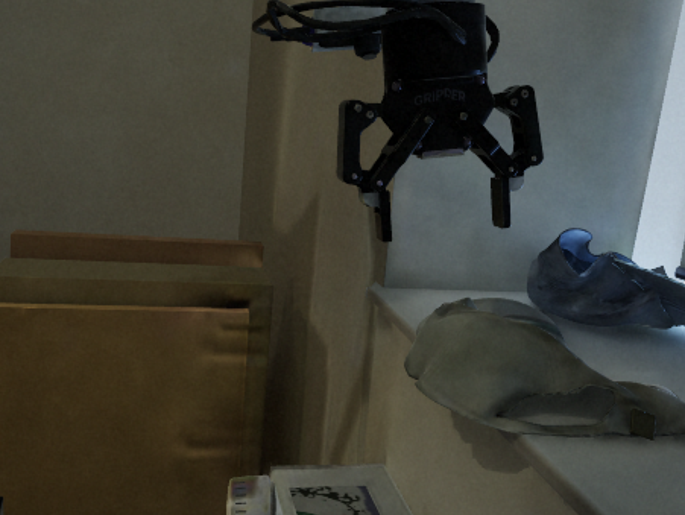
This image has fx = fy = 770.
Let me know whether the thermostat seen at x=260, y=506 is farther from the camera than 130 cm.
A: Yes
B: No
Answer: B
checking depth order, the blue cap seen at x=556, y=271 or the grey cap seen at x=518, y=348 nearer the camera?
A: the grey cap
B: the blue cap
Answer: A
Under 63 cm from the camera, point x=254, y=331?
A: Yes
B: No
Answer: B
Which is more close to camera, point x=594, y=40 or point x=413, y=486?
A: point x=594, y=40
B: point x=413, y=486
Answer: B
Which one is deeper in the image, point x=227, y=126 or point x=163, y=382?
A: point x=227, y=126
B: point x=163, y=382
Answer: A
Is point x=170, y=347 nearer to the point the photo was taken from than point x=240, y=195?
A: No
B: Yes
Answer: B
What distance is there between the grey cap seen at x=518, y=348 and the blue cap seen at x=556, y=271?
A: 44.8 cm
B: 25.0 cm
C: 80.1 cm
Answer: B
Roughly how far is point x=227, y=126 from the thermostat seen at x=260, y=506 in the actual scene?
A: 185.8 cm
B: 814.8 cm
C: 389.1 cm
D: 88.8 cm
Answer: A
